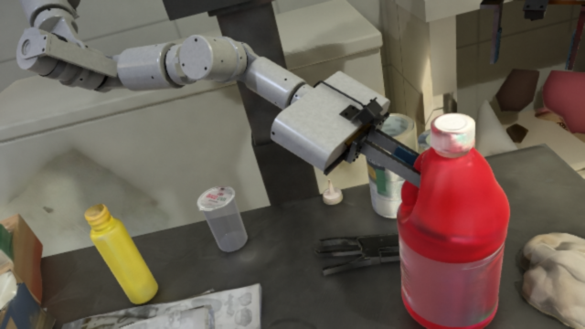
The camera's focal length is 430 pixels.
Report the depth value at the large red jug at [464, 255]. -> About 49.3 centimetres
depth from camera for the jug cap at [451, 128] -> About 46.4 centimetres
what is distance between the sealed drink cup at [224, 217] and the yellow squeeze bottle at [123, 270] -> About 19.4 centimetres
